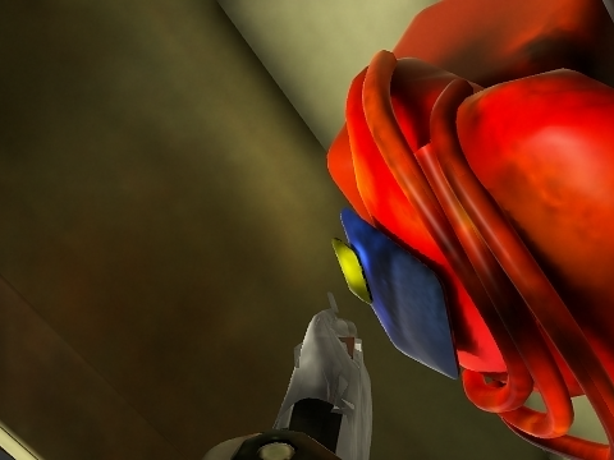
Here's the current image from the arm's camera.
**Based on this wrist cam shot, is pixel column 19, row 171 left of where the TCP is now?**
Yep.

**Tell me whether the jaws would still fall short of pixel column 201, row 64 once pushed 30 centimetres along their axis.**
Nope.

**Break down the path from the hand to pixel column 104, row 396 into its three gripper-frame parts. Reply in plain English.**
Seen from the gripper's frame, the fingertips reach pixel column 104, row 396 by moving 11.3 centimetres left, 3.9 centimetres down and 4.9 centimetres forward.

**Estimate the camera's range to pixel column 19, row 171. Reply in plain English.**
Relative to the camera, pixel column 19, row 171 sits at a depth of 22.3 centimetres.

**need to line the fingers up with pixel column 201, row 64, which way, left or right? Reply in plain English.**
To bring the tool in line with pixel column 201, row 64, nudge it left.

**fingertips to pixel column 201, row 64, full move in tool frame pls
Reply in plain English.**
Using the gripper's own axes, the move from the fingertips to pixel column 201, row 64 is 10.1 centimetres left, 3.6 centimetres up and 13.7 centimetres forward.

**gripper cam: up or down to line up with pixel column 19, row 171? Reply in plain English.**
In the gripper's camera frame, the direction toward pixel column 19, row 171 is up.

